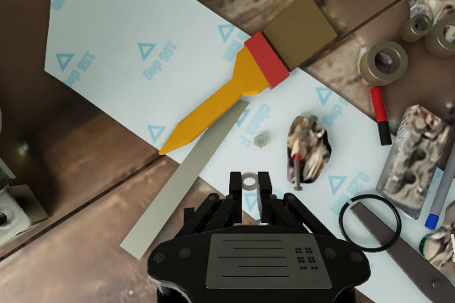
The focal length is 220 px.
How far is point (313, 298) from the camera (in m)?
0.077
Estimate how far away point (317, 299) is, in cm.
7.7
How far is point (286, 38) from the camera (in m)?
0.209
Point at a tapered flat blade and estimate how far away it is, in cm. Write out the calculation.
Location: (425, 277)
Edges: (416, 286), (434, 266)
Span in the image = sqrt((434 - 416)^2 + (286 - 266)^2) = 27 px
Actual span: about 2.5 cm
Depth = focal length * actual span / span in the image = 220 * 2.5 / 27 = 20.4 cm
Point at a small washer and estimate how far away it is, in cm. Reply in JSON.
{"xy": [248, 188], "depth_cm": 15.5}
